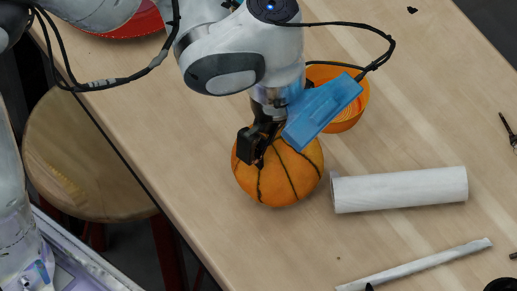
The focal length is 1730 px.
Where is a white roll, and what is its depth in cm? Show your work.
Position in the image: (416, 192)
Opposite edges: (331, 191), (467, 178)
Size in the image = √((467 − 331)² + (191 − 178)²) = 137 px
Physical size ≈ 20.6 cm
Depth = focal length × physical size ÷ size in the image = 1730 × 20.6 ÷ 137 = 260.1 cm
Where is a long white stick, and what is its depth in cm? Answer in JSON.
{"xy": [437, 260], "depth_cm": 257.2}
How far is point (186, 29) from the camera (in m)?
2.319
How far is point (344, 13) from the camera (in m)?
2.820
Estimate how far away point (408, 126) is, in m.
2.708
